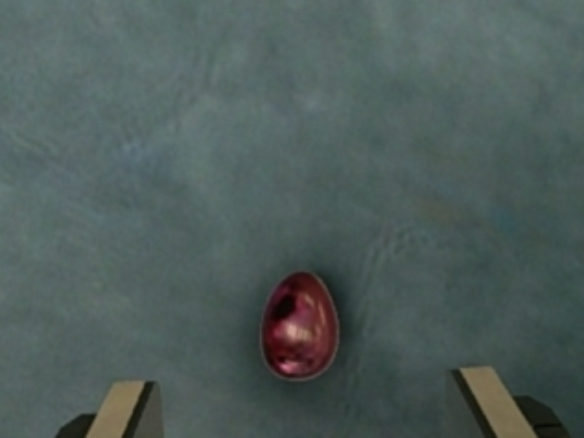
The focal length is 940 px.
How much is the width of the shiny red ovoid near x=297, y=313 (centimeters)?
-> 1.7 centimeters.
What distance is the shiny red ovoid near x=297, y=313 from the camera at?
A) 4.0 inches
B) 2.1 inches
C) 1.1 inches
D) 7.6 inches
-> D
